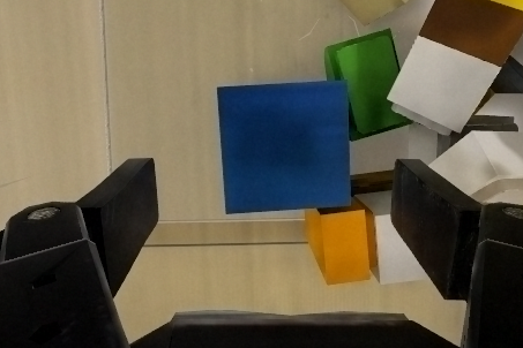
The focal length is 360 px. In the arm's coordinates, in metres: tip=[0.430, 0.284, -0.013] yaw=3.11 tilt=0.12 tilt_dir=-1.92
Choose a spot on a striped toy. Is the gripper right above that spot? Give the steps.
Striped toy: pixel (471, 55)
Where the gripper would land: (269, 164)
Error right in the picture ≈ 0.076 m
Error up in the picture ≈ 0.043 m
Picture right, in the arm's axes = (cos(yaw), sin(yaw)) = (cos(3.11), sin(3.11)) = (-1.000, 0.032)
Picture up, in the arm's axes = (-sin(yaw), cos(yaw)) = (-0.032, -1.000)
Move = error right · picture right + error up · picture up = 0.076 · (-1.000, 0.032) + 0.043 · (-0.032, -1.000) = (-0.077, -0.041) m
Target = tip + move = (0.430, 0.284) + (-0.077, -0.041) = (0.353, 0.243) m
Distance to move = √((-0.077)² + (-0.041)²) = 0.087 m
Lined up (within 0.02 m)? 0.087 ≥ 0.02, so no
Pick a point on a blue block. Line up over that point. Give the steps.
Blue block: pixel (291, 125)
Where the gripper would land: (269, 164)
Error right in the picture ≈ 0.009 m
Error up in the picture ≈ 0.016 m
Picture right, in the arm's axes = (cos(yaw), sin(yaw)) = (cos(3.11), sin(3.11)) = (-1.000, 0.032)
Picture up, in the arm's axes = (-sin(yaw), cos(yaw)) = (-0.032, -1.000)
Move = error right · picture right + error up · picture up = 0.009 · (-1.000, 0.032) + 0.016 · (-0.032, -1.000) = (-0.010, -0.016) m
Target = tip + move = (0.430, 0.284) + (-0.010, -0.016) = (0.420, 0.268) m
Distance to move = √((-0.010)² + (-0.016)²) = 0.019 m
Lined up before moving (within 0.02 m)? 0.019 < 0.02, so yes
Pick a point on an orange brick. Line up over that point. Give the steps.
Orange brick: pixel (352, 242)
Where the gripper would land: (269, 164)
Error right in the picture ≈ 0.036 m
Error up in the picture ≈ -0.035 m
Picture right, in the arm's axes = (cos(yaw), sin(yaw)) = (cos(3.11), sin(3.11)) = (-1.000, 0.032)
Picture up, in the arm's axes = (-sin(yaw), cos(yaw)) = (-0.032, -1.000)
Move = error right · picture right + error up · picture up = 0.036 · (-1.000, 0.032) + (-0.035) · (-0.032, -1.000) = (-0.035, 0.036) m
Target = tip + move = (0.430, 0.284) + (-0.035, 0.036) = (0.395, 0.320) m
Distance to move = √((-0.035)² + 0.036²) = 0.050 m
Lined up before moving (within 0.02 m)? 0.050 ≥ 0.02, so no
